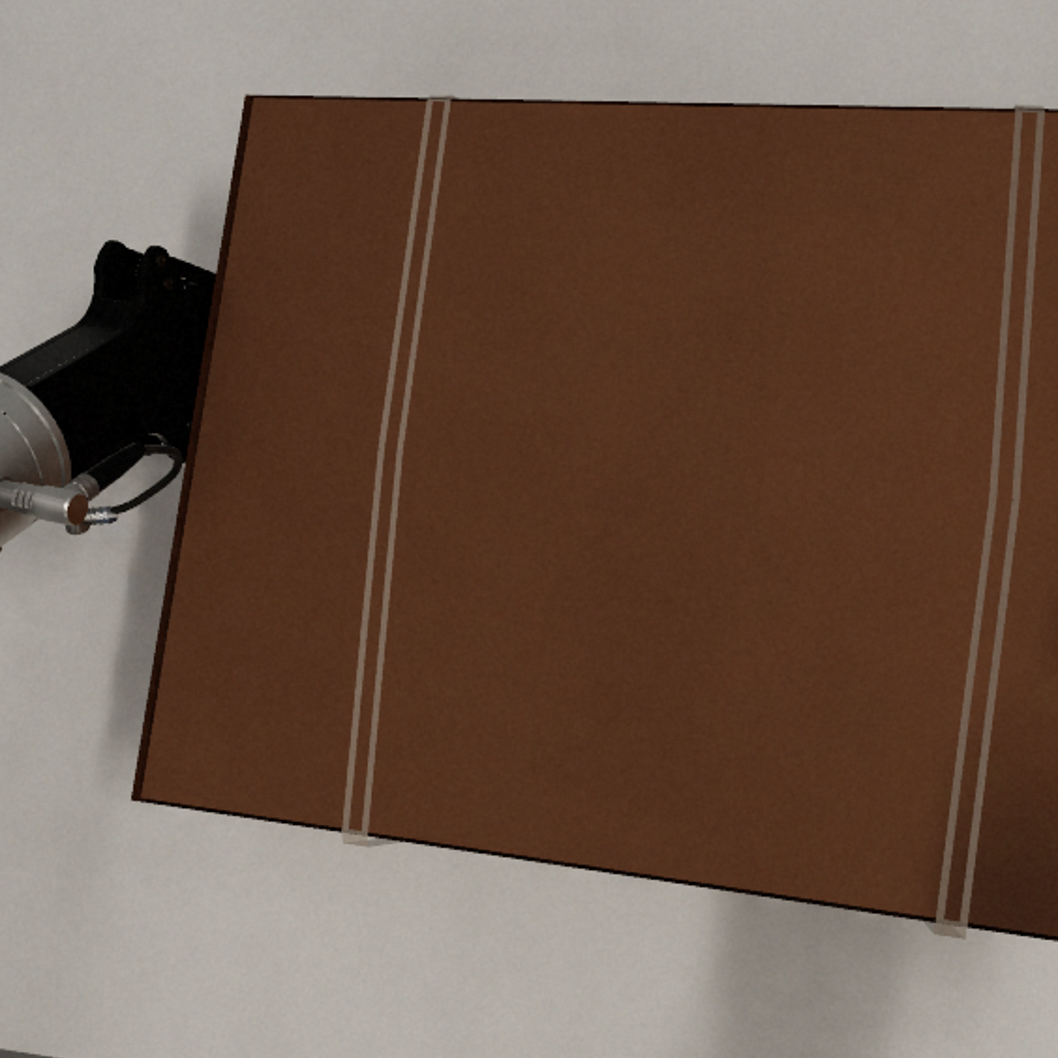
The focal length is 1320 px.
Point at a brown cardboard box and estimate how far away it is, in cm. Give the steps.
Location: (970, 574)
Opposite edges: (681, 883), (710, 103)
Size in pixels = √((710 − 681)² + (883 − 103)²) = 781 px
True size ≈ 28.2 cm
Depth = focal length × true size ÷ size in pixels = 1320 × 28.2 ÷ 781 = 47.7 cm
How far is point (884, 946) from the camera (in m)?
0.572
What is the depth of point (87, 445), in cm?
47.4
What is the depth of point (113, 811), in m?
0.647
